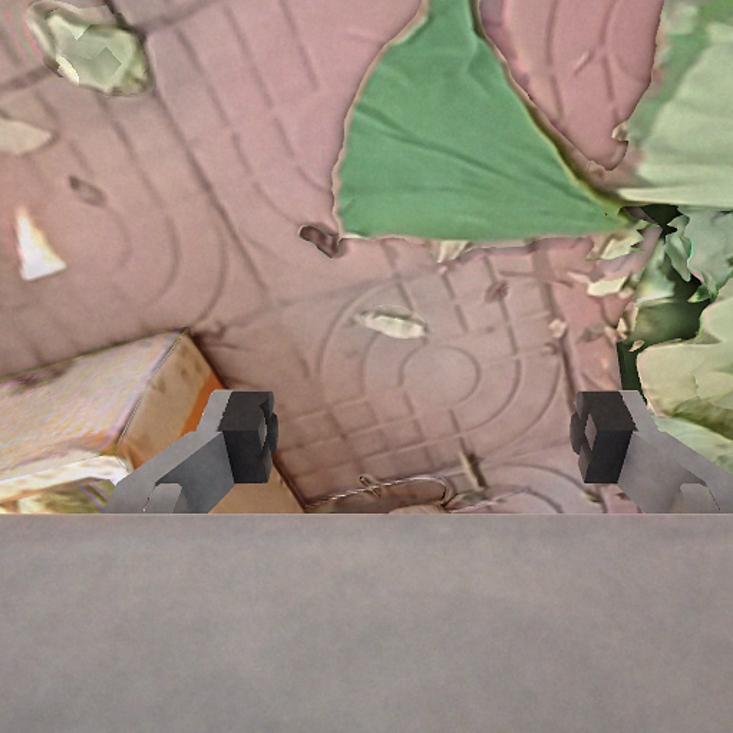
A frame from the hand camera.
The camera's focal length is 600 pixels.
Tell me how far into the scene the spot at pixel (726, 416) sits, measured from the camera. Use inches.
approx. 26.7 inches
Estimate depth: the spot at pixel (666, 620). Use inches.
approx. 3.5 inches
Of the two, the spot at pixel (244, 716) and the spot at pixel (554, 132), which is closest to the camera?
the spot at pixel (244, 716)
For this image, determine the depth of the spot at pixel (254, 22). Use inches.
approx. 20.9 inches
